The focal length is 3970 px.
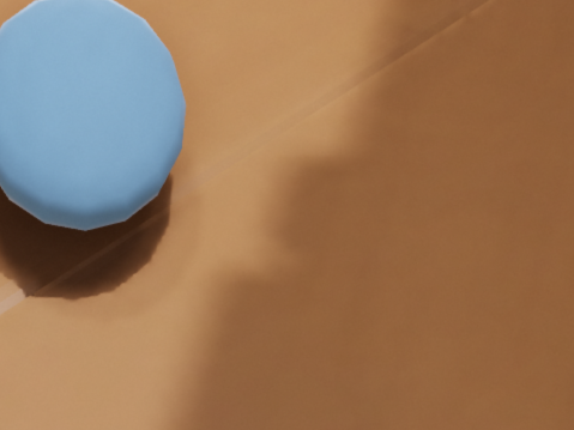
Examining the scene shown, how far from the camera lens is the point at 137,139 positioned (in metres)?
0.57

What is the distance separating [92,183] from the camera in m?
0.57

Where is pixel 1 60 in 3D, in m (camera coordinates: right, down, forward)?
(-0.042, -0.023, 0.589)

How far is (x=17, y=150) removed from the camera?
1.883 feet

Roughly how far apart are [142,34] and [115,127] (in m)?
0.03

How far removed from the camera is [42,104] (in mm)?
578

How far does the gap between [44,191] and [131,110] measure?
1.9cm

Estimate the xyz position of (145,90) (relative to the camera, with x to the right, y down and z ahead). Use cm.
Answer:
(-2.1, -1.8, 58.3)

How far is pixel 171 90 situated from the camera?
58.7 cm

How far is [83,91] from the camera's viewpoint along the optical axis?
1.902ft

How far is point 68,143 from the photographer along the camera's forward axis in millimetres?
573

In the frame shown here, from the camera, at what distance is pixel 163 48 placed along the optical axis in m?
0.60

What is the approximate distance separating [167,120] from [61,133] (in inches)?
0.66

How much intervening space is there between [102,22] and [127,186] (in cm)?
3.5

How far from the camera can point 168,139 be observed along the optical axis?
579 millimetres

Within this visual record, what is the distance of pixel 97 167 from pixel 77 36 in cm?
2.8

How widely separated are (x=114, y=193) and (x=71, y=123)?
0.043ft

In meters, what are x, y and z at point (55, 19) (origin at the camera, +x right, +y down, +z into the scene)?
(-0.035, -0.029, 0.595)
